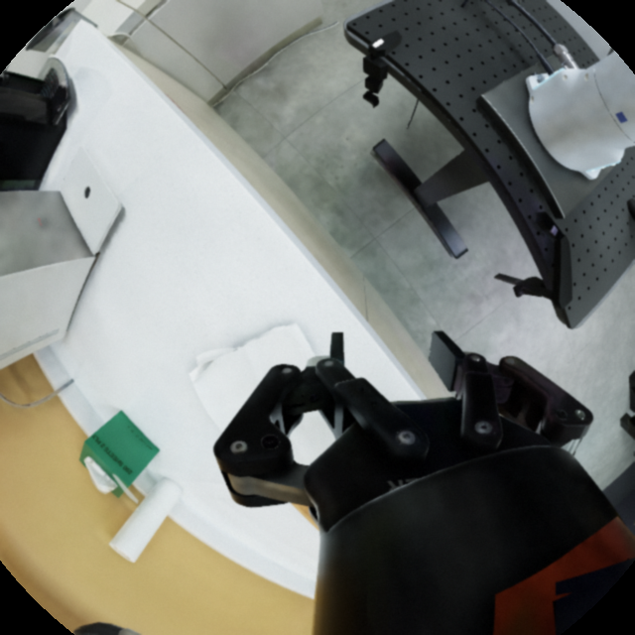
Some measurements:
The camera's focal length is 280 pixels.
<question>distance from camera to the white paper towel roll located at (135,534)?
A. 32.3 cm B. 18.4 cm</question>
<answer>A</answer>
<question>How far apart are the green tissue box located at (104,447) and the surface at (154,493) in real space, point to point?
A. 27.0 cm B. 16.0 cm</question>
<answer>B</answer>
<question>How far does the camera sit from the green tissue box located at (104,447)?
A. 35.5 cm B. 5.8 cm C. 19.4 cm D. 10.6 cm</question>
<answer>A</answer>
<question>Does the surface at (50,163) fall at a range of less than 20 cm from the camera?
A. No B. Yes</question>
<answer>A</answer>
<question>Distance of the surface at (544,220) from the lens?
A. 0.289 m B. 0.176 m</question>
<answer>A</answer>
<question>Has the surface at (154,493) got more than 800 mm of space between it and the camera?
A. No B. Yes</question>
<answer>A</answer>
